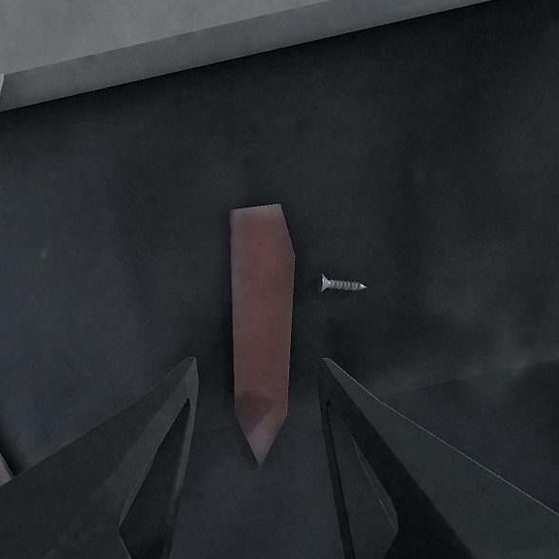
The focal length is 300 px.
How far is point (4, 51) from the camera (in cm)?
9.4
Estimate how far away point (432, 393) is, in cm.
13.3
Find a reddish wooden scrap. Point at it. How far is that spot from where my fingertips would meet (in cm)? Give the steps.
Where the fingertips would meet: pixel (258, 372), depth ≈ 11.5 cm
Reddish wooden scrap: pixel (262, 228), depth ≈ 11.8 cm
Ahead = object depth - fingertip depth = 11.8 - 11.5 = 0.3 cm
Right of the fingertips ≈ 0.2 cm
Down from the fingertips ≈ -5.5 cm
Distance = sqrt(ahead^2 + right^2 + down^2) = sqrt(0.3^2 + 0.2^2 + (-5.5)^2) = 5.5 cm
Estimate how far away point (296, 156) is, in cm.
11.7
